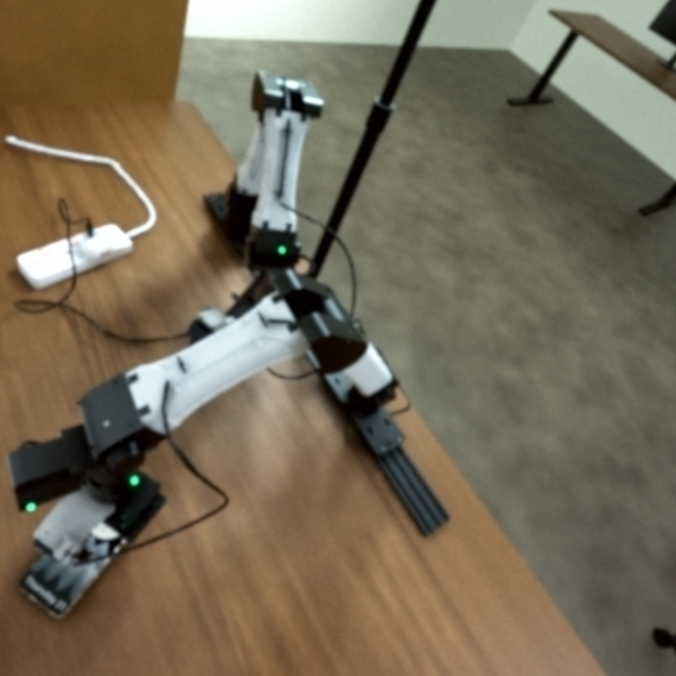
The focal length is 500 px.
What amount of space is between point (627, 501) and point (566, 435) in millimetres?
314

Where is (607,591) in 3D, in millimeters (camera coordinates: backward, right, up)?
(-1786, 911, -847)

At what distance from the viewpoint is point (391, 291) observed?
2310mm

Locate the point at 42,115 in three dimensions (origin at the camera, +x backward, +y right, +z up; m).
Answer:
(-1.161, -0.708, 0.533)

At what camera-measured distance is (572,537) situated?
6.107 feet

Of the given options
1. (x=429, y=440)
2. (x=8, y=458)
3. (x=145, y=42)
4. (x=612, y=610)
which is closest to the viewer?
(x=8, y=458)

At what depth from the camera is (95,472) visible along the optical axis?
1.877 ft

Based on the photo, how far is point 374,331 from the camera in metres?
2.13

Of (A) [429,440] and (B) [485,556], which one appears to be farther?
(A) [429,440]

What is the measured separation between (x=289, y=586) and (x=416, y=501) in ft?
0.83

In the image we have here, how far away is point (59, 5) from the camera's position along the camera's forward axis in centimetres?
103.2

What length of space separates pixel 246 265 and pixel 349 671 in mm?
601

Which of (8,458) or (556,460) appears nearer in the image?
(8,458)

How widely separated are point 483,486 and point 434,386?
16.33 inches

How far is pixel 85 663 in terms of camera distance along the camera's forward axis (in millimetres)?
641

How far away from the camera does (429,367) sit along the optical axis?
2.12 m

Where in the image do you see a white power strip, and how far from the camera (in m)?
(55, 262), 0.907 m

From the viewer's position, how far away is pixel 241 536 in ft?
2.55
